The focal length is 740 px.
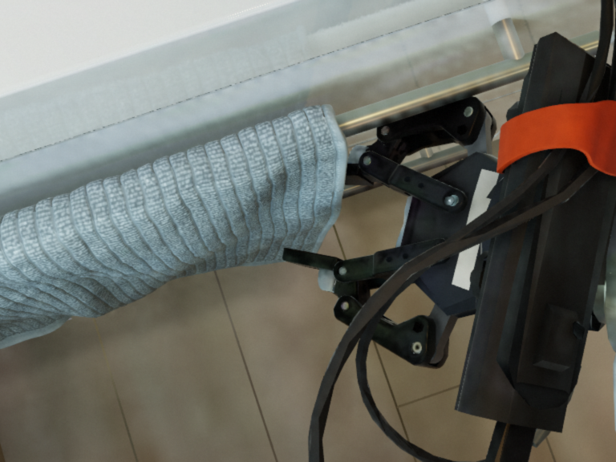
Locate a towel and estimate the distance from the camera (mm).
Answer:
[147, 246], 396 mm

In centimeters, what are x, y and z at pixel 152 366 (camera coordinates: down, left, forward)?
(20.6, 23.7, 112.5)

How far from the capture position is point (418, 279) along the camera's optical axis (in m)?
0.376

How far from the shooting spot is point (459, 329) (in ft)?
3.748

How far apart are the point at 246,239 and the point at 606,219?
0.298 metres

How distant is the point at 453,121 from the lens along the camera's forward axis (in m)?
0.384

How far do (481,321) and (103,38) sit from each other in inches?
6.54

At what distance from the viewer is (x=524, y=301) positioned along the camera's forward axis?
0.253 meters

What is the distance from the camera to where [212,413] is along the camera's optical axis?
1119 millimetres

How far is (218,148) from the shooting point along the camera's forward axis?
364 mm

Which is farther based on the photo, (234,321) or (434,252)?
(234,321)

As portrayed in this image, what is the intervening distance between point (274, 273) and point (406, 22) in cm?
83.9

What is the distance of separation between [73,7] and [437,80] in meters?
0.260

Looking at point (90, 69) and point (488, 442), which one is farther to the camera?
point (488, 442)

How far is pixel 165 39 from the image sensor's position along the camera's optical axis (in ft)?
0.859

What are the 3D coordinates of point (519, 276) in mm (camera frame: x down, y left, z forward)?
(15, -72, 256)

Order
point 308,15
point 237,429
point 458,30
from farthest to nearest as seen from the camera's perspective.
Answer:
1. point 237,429
2. point 458,30
3. point 308,15

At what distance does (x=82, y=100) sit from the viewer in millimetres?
288
